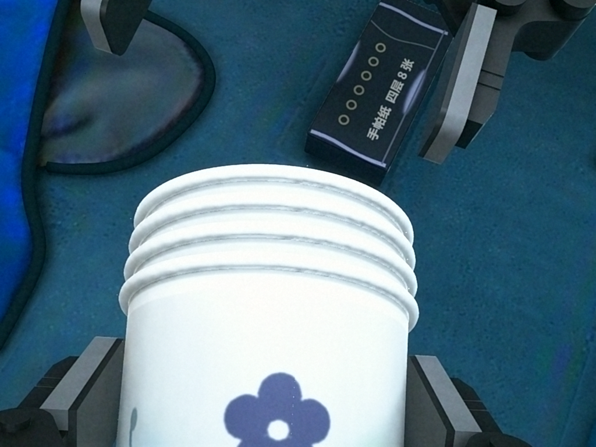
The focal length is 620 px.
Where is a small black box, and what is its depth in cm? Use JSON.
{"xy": [356, 136], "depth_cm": 35.8}
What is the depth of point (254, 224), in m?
0.123
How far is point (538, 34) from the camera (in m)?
0.171
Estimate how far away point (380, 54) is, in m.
0.377
